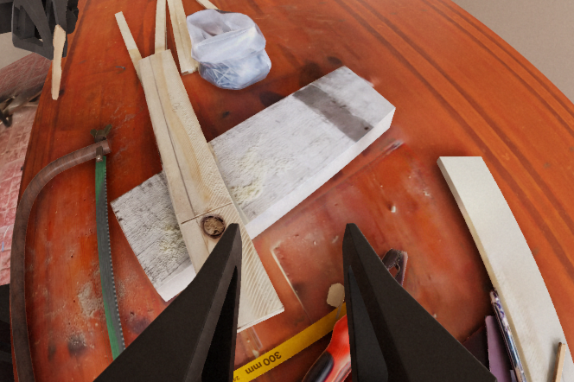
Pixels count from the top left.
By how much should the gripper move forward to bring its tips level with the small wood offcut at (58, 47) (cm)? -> 14.6 cm
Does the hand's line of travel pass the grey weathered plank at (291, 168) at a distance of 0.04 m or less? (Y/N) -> N
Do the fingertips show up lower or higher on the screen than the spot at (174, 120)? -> lower
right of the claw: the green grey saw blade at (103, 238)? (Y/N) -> N
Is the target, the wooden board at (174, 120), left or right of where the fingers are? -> left
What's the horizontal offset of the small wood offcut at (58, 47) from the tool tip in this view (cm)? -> 18.6 cm left
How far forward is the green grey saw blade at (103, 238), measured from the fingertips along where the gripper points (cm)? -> 8.3 cm
